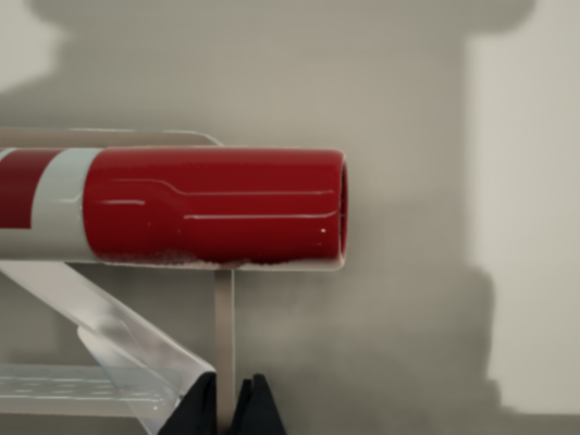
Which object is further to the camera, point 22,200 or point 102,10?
point 102,10

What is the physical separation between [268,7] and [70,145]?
0.040 m

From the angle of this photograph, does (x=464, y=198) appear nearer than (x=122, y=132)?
No

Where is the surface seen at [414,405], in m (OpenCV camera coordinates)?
(0.023, 0.035, 0.121)

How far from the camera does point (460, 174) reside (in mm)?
110

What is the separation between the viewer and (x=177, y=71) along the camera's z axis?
0.109 metres

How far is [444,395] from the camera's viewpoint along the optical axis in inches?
4.72

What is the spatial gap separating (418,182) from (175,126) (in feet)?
0.141

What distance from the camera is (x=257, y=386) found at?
10.2 cm

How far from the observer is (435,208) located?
0.111 m

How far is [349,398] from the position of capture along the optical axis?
121mm

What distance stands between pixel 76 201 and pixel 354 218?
5.1 cm

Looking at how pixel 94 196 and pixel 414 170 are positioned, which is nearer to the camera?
pixel 94 196

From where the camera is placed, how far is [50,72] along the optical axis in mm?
110

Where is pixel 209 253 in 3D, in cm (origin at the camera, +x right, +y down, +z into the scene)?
(-0.9, 0.4, 7.4)

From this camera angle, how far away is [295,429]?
12.4 centimetres

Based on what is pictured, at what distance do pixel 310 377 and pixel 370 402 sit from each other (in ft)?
0.041
